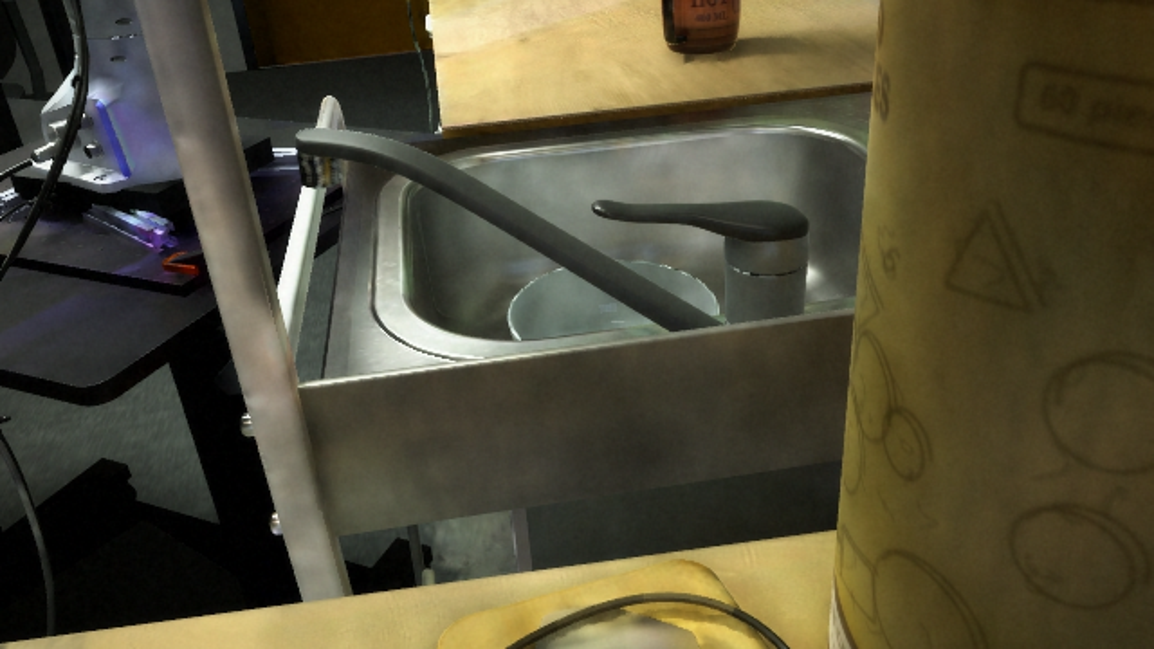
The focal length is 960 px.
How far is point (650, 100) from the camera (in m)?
1.01
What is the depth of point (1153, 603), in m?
0.21
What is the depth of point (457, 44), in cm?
127.9
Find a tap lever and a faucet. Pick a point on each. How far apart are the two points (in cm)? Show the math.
Tap lever: pixel (769, 217), depth ≈ 49.0 cm
Faucet: pixel (583, 256), depth ≈ 53.0 cm
Difference in the image plane ≈ 9.6 cm
Depth difference = 53.0 − 49.0 = 4.0 cm
Total distance = √(difference in the image plane² + depth difference²) = √(9.6² + 4.0²) = 10.4 cm
